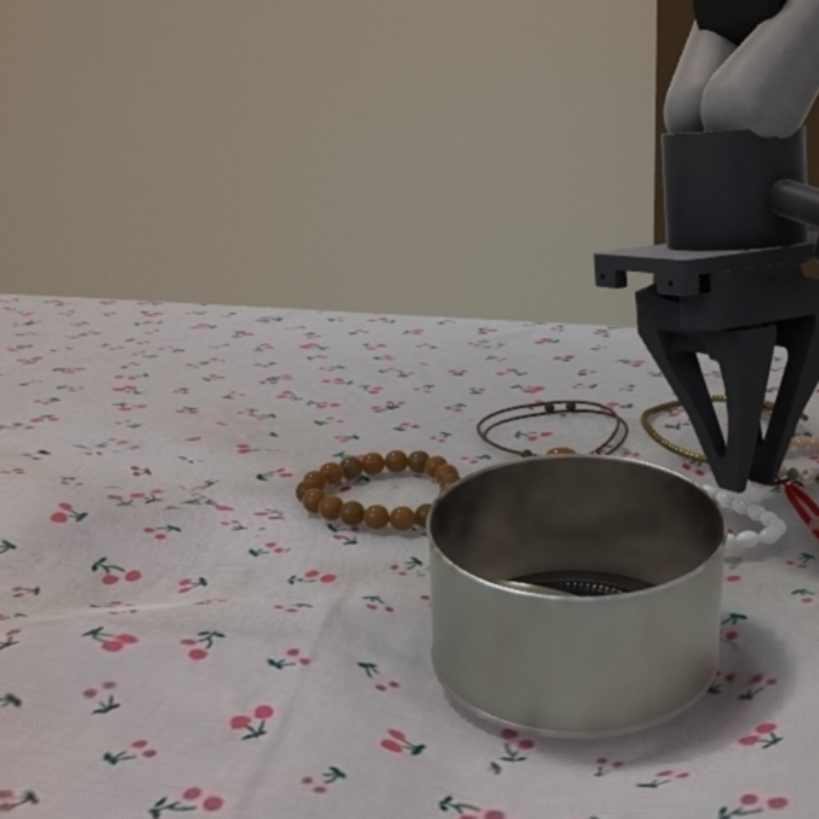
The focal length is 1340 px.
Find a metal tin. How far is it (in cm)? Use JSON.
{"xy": [573, 656], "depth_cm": 40.8}
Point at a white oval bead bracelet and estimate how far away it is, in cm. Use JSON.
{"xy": [777, 528], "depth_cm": 54.1}
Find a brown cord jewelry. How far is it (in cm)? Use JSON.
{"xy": [570, 408], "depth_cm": 68.5}
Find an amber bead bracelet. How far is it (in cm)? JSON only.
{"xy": [377, 516], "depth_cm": 55.1}
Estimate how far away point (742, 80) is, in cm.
50.3
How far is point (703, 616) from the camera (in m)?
0.427
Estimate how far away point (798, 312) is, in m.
0.520
